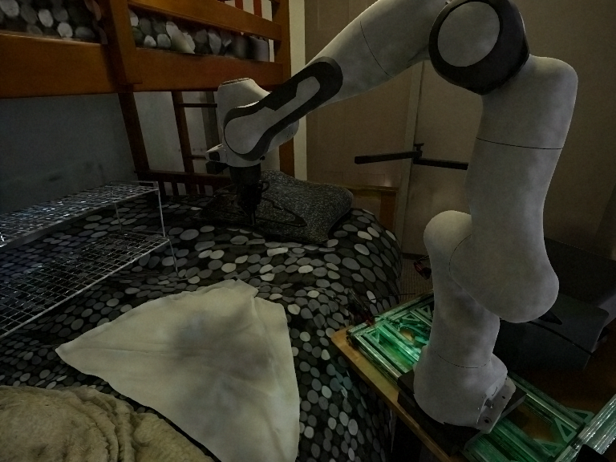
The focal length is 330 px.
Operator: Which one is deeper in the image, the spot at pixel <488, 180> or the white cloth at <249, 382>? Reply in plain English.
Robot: Comparing how far the white cloth at <249, 382> and the spot at pixel <488, 180> are from the camera, the farther is the white cloth at <249, 382>.
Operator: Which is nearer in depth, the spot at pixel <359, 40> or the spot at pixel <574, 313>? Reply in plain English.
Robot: Of the two, the spot at pixel <359, 40> and the spot at pixel <574, 313>, the one nearest the camera is the spot at pixel <359, 40>.
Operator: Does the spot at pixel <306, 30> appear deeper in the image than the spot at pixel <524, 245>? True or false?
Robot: true
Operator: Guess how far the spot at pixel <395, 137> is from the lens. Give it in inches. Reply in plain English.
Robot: The camera is separated from the spot at pixel <395, 137> by 94 in.
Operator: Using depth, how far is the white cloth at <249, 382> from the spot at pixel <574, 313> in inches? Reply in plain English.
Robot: The segment joining the white cloth at <249, 382> and the spot at pixel <574, 313> has a length of 29 in.
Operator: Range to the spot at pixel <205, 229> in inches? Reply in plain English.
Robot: Seen from the camera, the spot at pixel <205, 229> lies at a depth of 61 in.
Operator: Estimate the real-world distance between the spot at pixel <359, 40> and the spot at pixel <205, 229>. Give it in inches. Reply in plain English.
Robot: The Euclidean distance from the spot at pixel <359, 40> to the spot at pixel <205, 229> measures 48 in.
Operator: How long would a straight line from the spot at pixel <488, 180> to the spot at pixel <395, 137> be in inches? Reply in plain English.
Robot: The straight-line distance between the spot at pixel <488, 180> and the spot at pixel <395, 137> is 80 in.
